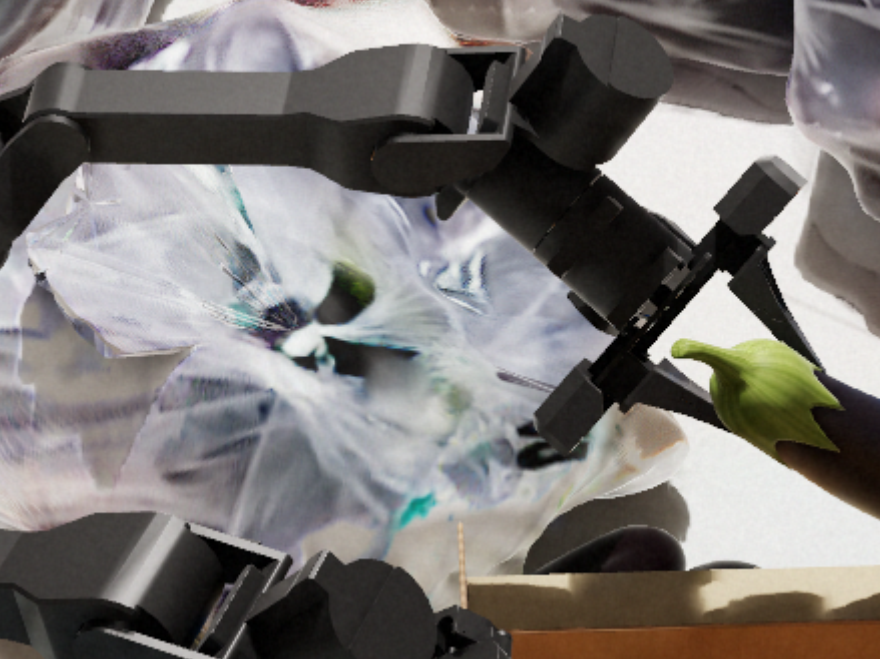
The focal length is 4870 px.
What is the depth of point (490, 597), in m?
2.65
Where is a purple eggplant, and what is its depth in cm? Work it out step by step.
Pixel: (836, 437)
Opposite edges: (805, 478), (849, 386)
Size in the image = sqrt((849 - 805)**2 + (478 - 386)**2) = 102 px
Physical size ~ 5.4 cm
Depth = focal length * physical size / size in the image = 4870 * 5.4 / 102 = 257.8 cm
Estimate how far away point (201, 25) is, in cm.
315.7
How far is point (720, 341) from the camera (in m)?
3.20
